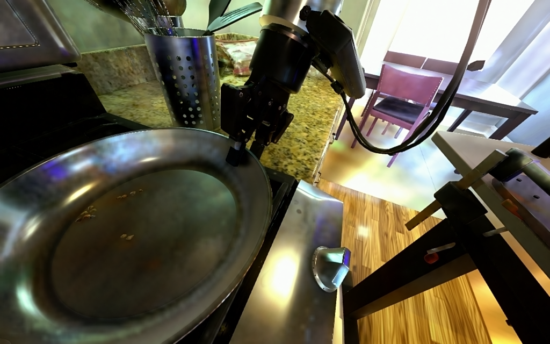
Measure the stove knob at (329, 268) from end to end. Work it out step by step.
Actual span ≈ 4.2 cm
Edges: (310, 266), (348, 270)
Apparent span = sqrt((348 - 310)^2 + (270 - 266)^2) = 38 px
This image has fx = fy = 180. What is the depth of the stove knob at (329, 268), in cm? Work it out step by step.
Distance from the camera = focal length * actual span / apparent span = 180 * 4.2 / 38 = 19.9 cm
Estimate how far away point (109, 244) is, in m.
0.195
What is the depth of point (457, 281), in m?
1.110
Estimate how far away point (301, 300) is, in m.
0.190
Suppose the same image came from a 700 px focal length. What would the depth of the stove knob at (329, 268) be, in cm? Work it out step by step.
Distance from the camera = focal length * actual span / apparent span = 700 * 4.2 / 38 = 77.4 cm
